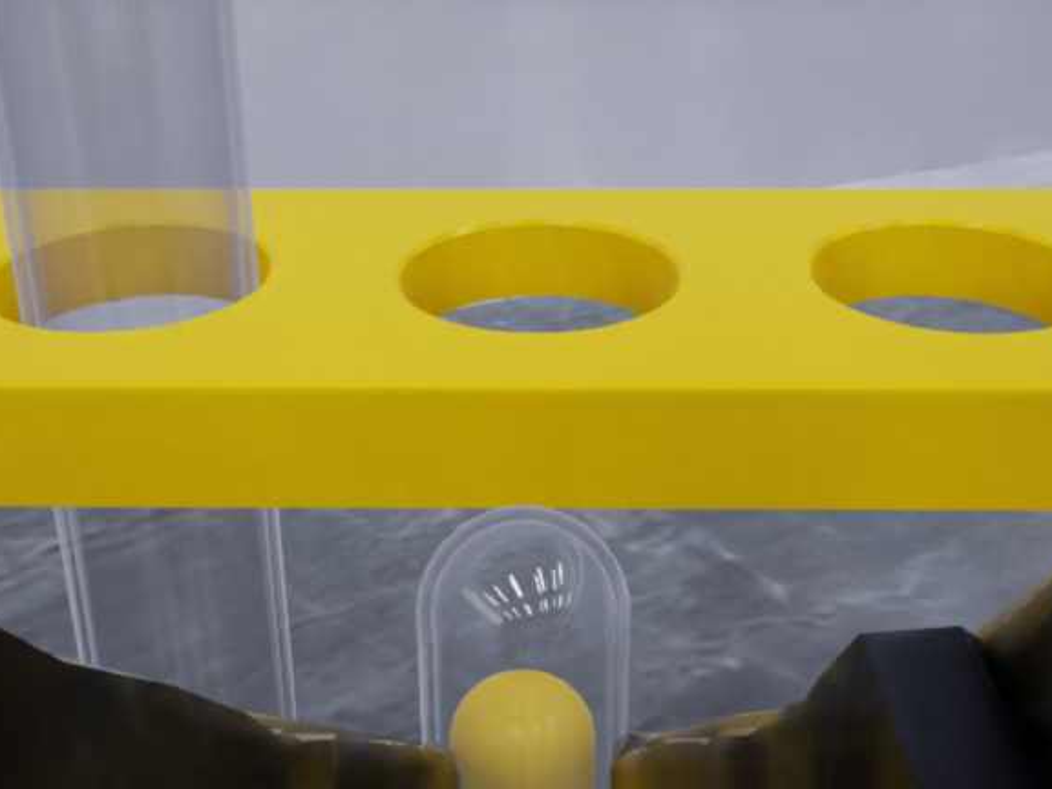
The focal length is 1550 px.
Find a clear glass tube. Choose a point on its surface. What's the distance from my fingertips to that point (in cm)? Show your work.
Where the fingertips would meet: at (525, 681), depth: about 9.1 cm
Clear glass tube: at (492, 592), depth: about 7.8 cm
Ahead = object depth - fingertip depth = 7.8 - 9.1 = -1.3 cm
Right of the fingertips: about -0.2 cm
Down from the fingertips: about -0.7 cm
Total distance = sqrt(ahead^2 + right^2 + down^2) = sqrt((-1.3)^2 + (-0.2)^2 + (-0.7)^2) = 1.5 cm
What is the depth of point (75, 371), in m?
0.105
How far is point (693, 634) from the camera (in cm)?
23.2
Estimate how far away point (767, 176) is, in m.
0.408
